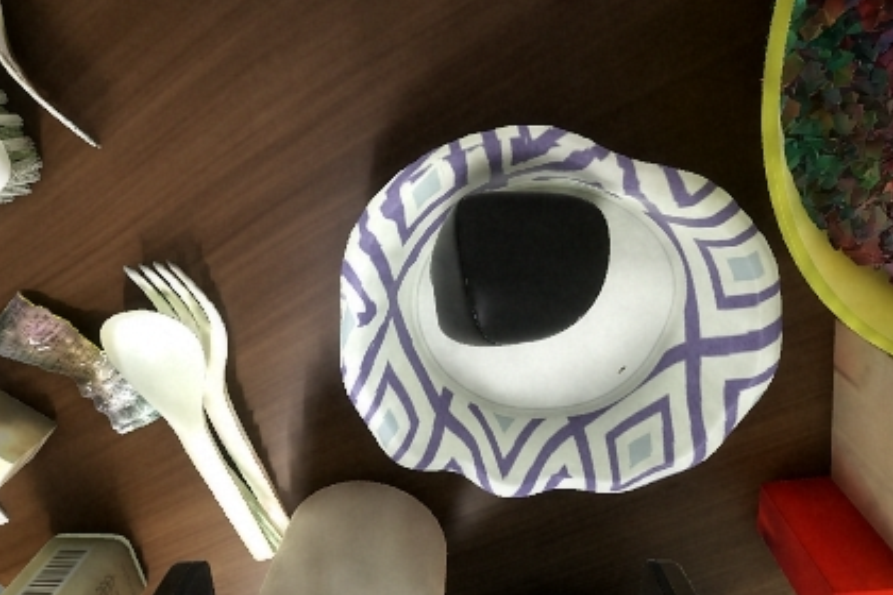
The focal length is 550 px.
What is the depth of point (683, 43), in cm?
17.3
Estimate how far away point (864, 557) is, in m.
0.207
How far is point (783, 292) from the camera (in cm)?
20.8
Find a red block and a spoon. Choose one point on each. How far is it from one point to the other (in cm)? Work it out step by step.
Red block: pixel (821, 545), depth: about 21.5 cm
Spoon: pixel (171, 353), depth: about 22.8 cm
Gap in the image plane: about 27.2 cm
Depth gap = 22.8 - 21.5 = 1.3 cm
Total distance = sqrt(gap in the image plane^2 + depth gap^2) = sqrt(27.2^2 + 1.3^2) = 27.2 cm
